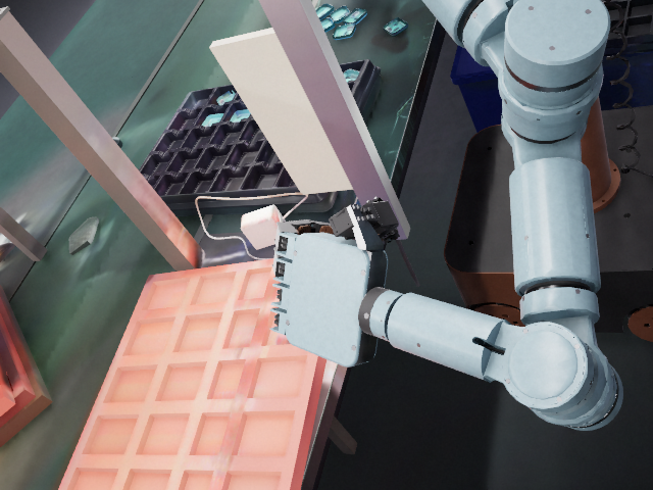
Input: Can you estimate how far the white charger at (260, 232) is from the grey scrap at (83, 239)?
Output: roughly 16.6 in
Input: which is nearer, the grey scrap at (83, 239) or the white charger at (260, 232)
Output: Looks like the white charger.
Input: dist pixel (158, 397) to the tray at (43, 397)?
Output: Somewhere around 8.5 in.
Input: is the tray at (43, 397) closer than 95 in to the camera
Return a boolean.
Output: True
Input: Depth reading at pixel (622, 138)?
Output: Pixel (622, 138) sits about 58.7 in away.
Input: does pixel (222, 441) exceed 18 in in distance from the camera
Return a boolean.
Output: True
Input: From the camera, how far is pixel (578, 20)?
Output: 19.3 in, roughly.
